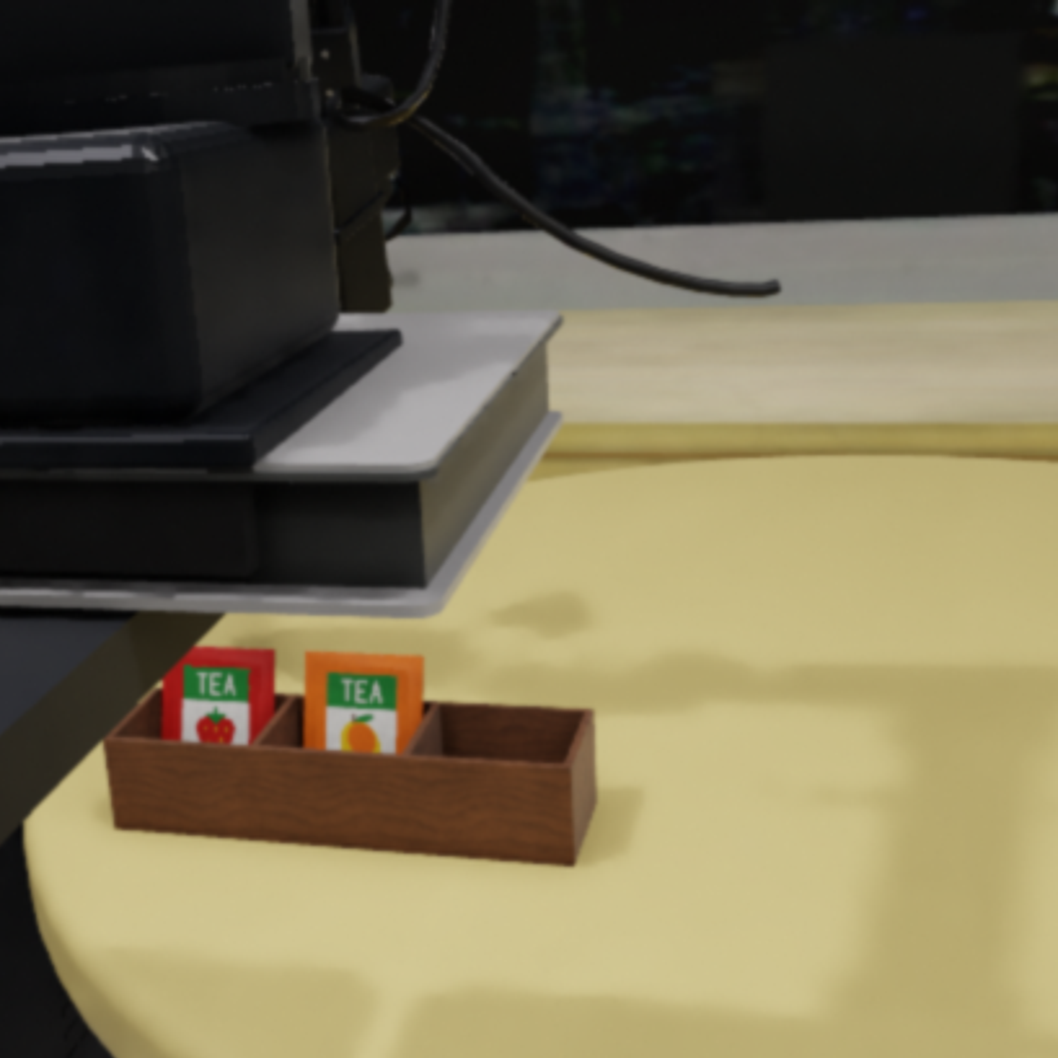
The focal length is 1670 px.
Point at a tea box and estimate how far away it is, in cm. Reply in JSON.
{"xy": [482, 795], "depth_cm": 79.7}
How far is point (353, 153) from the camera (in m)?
0.781
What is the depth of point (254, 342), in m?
0.407
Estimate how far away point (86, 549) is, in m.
0.387
